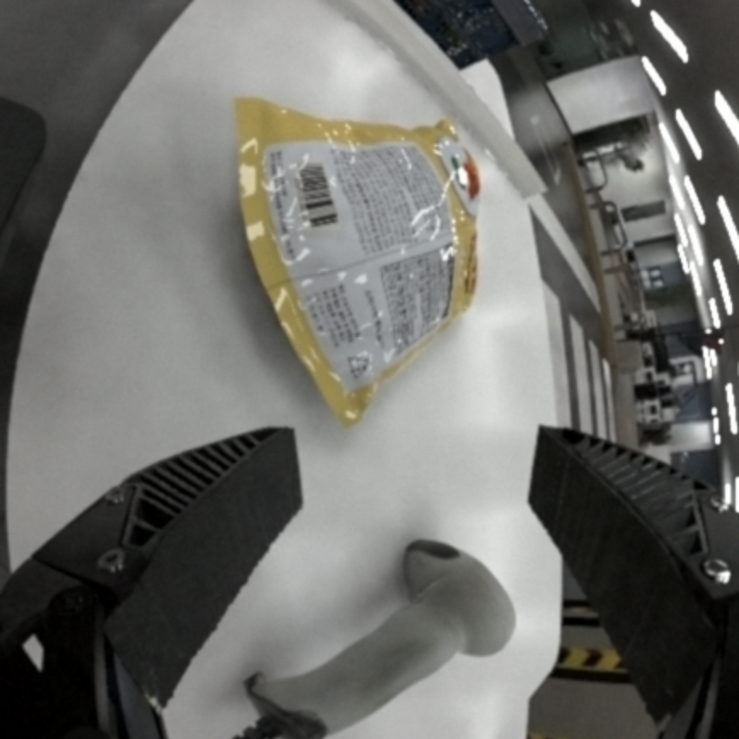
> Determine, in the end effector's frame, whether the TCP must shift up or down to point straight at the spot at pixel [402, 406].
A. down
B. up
A
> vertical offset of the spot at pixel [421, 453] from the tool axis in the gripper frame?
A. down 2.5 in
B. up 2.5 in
A
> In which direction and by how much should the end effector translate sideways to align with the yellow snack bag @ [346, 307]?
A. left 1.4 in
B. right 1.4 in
A
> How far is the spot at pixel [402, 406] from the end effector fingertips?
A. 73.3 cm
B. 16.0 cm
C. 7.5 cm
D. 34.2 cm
B
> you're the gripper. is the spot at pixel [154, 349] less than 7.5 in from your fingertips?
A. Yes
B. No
A
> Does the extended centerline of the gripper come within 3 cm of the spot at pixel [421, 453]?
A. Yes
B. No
B
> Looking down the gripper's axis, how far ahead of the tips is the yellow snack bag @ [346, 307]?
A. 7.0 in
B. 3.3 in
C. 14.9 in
B
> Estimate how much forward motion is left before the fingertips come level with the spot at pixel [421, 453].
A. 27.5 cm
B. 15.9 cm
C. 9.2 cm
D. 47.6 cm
B
